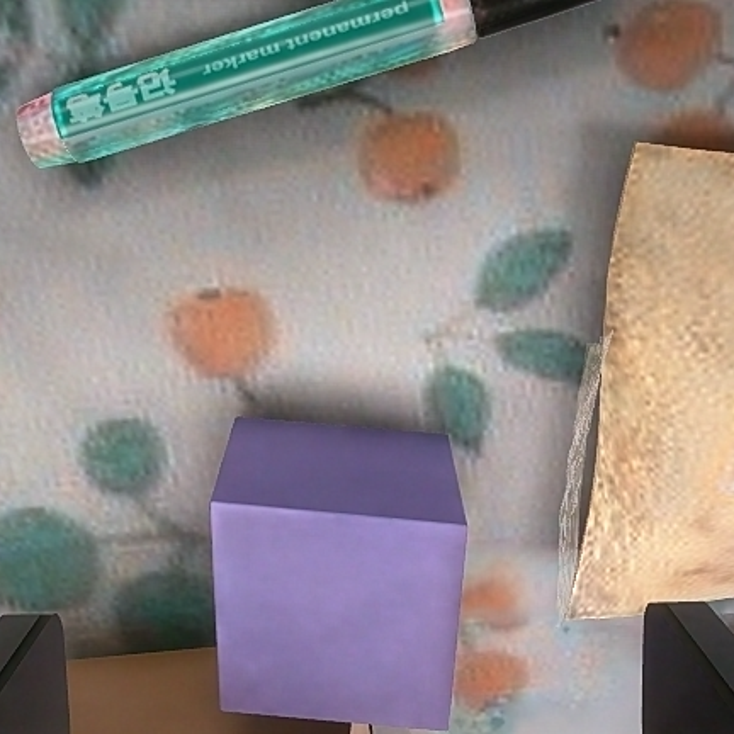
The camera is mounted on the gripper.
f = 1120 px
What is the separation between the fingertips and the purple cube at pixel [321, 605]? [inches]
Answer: Roughly 3.4 in.
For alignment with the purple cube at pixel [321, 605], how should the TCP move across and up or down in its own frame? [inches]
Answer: 0.2 in left and 0.9 in down.
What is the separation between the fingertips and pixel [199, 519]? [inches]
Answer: Roughly 5.5 in.
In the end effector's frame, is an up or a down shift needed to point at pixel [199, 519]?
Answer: Down.
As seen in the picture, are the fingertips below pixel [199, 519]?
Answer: Yes.
